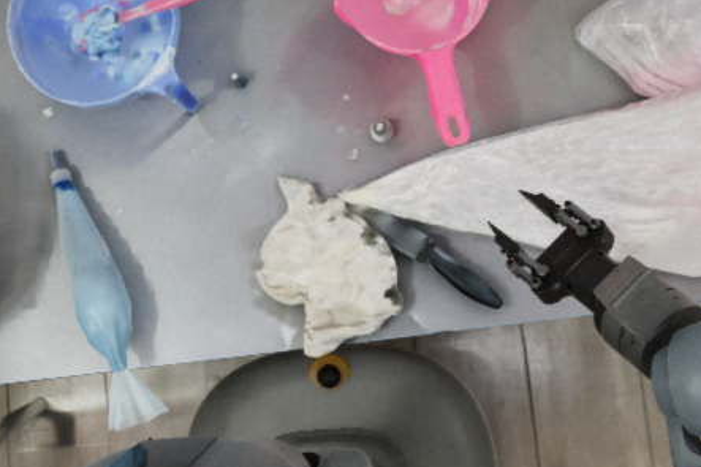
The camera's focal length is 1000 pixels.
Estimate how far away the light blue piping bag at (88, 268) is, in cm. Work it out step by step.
Actual size: about 29.7 cm
Edge pixels: (60, 182), (139, 424)
Size in the image = sqrt((139 - 60)^2 + (424 - 182)^2) = 255 px
Depth = focal length * actual size / size in the image = 1000 * 29.7 / 255 = 116.5 cm
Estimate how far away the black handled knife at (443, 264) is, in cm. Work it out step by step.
Actual size: about 20.2 cm
Edge pixels: (354, 204), (502, 304)
Size in the image = sqrt((502 - 354)^2 + (304 - 204)^2) = 179 px
Depth = focal length * actual size / size in the image = 1000 * 20.2 / 179 = 112.8 cm
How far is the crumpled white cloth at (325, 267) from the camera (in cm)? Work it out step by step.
Actual size: about 16.9 cm
Edge pixels: (287, 209), (369, 333)
Size in the image = sqrt((369 - 287)^2 + (333 - 209)^2) = 149 px
Depth = focal length * actual size / size in the image = 1000 * 16.9 / 149 = 113.4 cm
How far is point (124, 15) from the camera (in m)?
1.155
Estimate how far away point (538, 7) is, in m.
1.145
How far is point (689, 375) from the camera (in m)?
0.769
